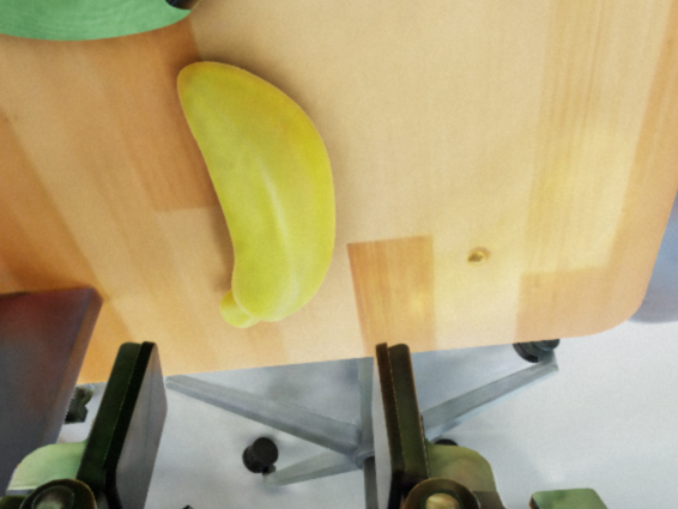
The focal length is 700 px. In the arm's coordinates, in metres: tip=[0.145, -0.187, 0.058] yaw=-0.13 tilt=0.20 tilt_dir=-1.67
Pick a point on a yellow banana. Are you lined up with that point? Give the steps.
Yellow banana: at (290, 258)
Going straight down, the gripper lands at: (275, 215)
Gap right in the image ≈ 0.004 m
Gap up in the image ≈ -0.015 m
Image right, in the arm's axes = (cos(yaw), sin(yaw)) = (cos(-0.13), sin(-0.13)) = (0.992, -0.130)
Image up, in the arm's axes = (-sin(yaw), cos(yaw)) = (0.130, 0.992)
Move = gap right * image right + gap up * image up = 0.004 * (0.992, -0.130) + (-0.015) * (0.130, 0.992) = (0.002, -0.015) m
Target = tip + move = (0.145, -0.187) + (0.002, -0.015) = (0.147, -0.202) m
Distance to move = sqrt(0.002^2 + (-0.015)^2) = 0.015 m
Lined up (within 0.02 m)? 0.015 < 0.02, so yes
